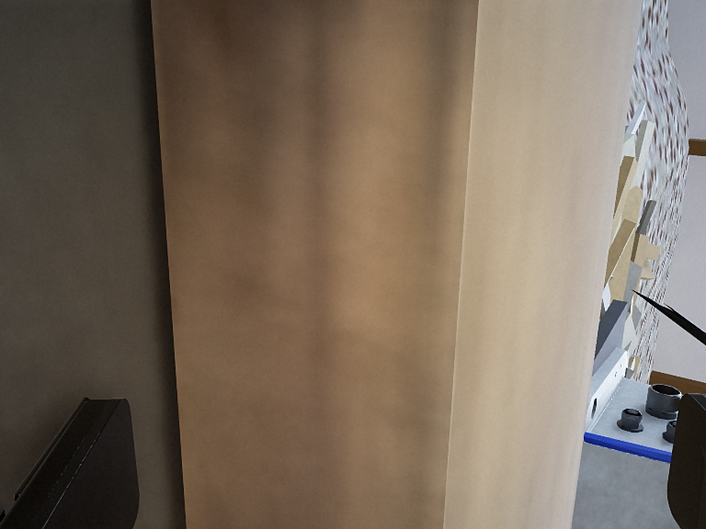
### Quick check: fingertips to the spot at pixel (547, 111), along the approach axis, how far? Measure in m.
0.016 meters.

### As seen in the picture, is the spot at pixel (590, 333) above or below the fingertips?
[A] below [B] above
B

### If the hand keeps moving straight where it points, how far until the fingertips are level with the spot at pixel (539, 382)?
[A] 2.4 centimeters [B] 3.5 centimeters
B

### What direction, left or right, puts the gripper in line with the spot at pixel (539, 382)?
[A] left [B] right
B

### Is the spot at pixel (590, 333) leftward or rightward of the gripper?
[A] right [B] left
A

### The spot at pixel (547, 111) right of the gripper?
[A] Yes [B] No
A

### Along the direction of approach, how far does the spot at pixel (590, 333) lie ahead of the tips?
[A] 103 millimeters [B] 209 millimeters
A

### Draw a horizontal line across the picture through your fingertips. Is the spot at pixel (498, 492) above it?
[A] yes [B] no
B

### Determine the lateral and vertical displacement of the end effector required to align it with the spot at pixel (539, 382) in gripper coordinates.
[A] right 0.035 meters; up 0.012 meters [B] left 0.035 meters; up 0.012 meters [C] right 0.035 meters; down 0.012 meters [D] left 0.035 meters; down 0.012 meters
C

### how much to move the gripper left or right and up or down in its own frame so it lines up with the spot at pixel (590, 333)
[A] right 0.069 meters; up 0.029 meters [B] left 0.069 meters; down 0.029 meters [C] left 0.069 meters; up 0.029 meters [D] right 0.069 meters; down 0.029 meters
D

